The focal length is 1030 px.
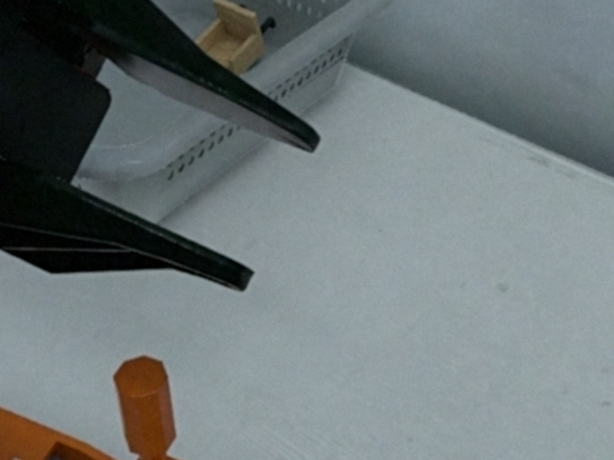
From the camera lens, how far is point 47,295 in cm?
70.8

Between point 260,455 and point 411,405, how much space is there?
0.101 m

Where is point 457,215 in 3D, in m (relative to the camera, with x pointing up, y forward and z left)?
(0.011, 0.788, -0.113)

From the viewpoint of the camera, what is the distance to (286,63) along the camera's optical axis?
74.3 cm

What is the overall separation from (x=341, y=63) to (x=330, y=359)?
30.3 centimetres

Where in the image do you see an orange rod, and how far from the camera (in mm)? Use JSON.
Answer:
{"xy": [146, 398], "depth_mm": 335}

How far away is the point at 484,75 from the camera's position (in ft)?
3.110

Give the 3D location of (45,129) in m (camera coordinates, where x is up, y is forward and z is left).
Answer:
(0.031, 0.317, 0.082)

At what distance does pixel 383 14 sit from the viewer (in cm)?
98.5

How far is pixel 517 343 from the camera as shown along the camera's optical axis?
27.36 inches

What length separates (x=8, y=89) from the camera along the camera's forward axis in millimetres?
300

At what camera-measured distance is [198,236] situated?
75.9cm

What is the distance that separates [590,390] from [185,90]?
1.474 ft

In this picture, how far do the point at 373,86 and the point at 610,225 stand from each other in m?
0.243

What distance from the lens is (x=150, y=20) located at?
27.8 cm
